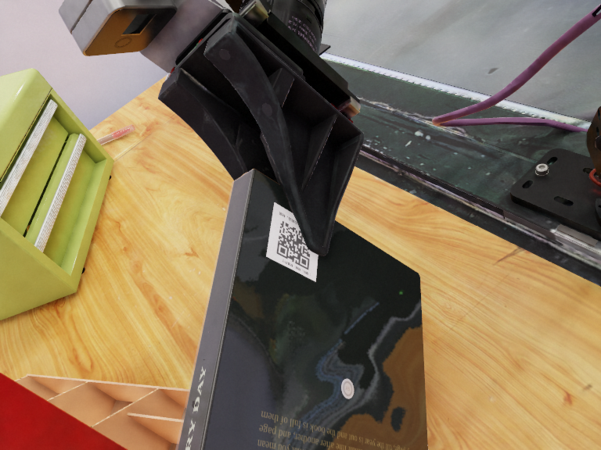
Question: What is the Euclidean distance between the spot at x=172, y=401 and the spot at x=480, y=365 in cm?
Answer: Measured point to point, the spot at x=172, y=401 and the spot at x=480, y=365 are 24.9 centimeters apart.

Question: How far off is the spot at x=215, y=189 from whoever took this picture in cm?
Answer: The scene depth at the spot at x=215, y=189 is 61.6 centimeters.

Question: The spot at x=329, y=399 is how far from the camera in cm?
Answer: The distance between the camera and the spot at x=329, y=399 comes out to 22.3 centimeters.

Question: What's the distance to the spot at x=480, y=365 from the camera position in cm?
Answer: The z-distance from the camera to the spot at x=480, y=365 is 34.1 centimeters.

